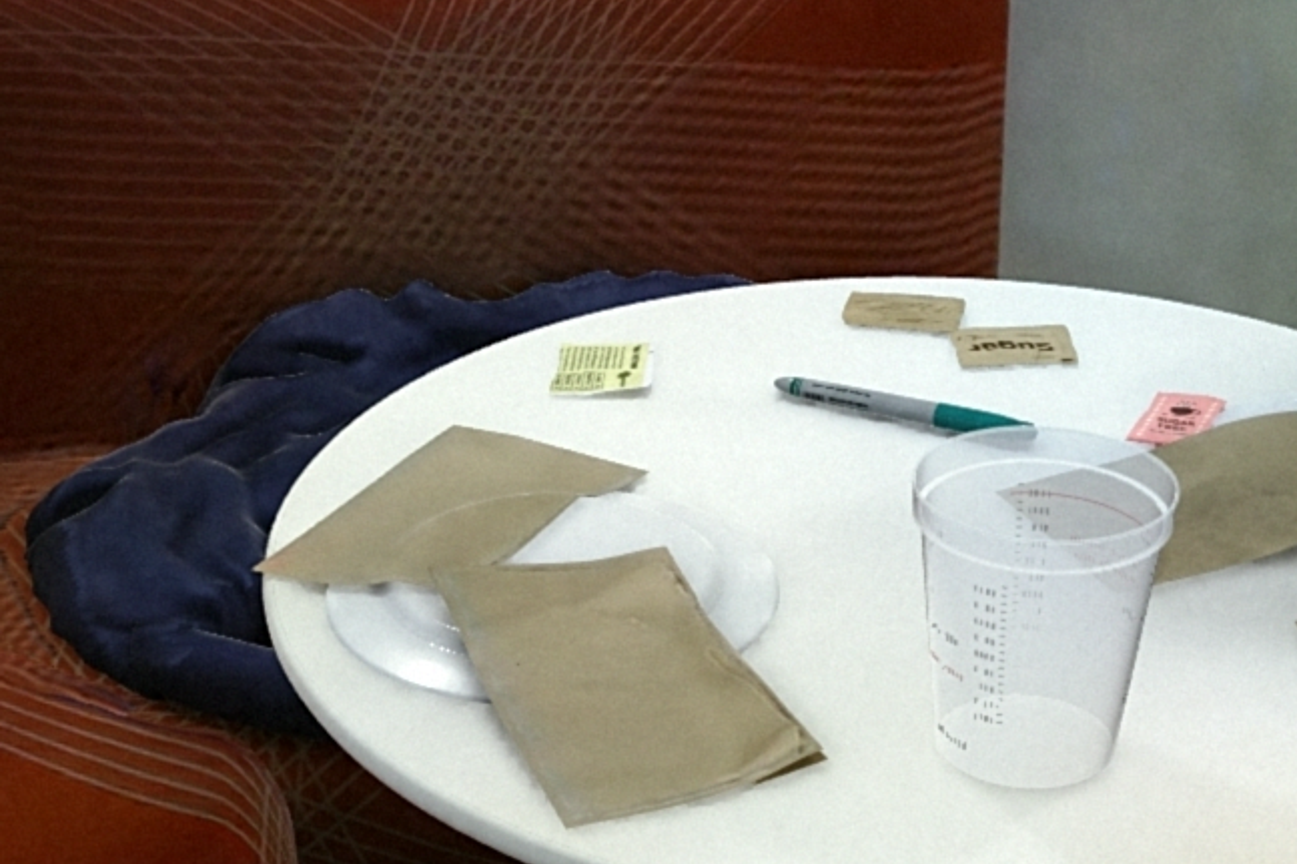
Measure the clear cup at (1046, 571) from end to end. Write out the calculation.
True size ≈ 13.6 cm
Edges: (1046, 426), (1046, 791)
Size in the image = 791 - 426 = 365 px
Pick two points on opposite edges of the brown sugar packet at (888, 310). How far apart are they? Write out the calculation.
True size ≈ 6.3 cm
Edges: (844, 307), (961, 315)
Size in the image = sqrt((961 - 844)^2 + (315 - 307)^2) = 117 px
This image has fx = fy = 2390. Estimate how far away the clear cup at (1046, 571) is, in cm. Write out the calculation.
Depth = focal length * true size / size in the image = 2390 * 13.6 / 365 = 89.1 cm
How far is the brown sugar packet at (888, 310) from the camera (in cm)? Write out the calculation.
Depth = focal length * true size / size in the image = 2390 * 6.3 / 117 = 128.7 cm
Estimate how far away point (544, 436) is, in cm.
113.4
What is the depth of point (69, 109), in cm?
171.2
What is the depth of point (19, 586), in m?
1.603
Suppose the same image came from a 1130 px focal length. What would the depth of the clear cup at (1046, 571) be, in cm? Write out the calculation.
Depth = focal length * true size / size in the image = 1130 * 13.6 / 365 = 42.1 cm
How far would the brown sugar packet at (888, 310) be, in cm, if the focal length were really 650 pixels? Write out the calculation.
Depth = focal length * true size / size in the image = 650 * 6.3 / 117 = 35.0 cm
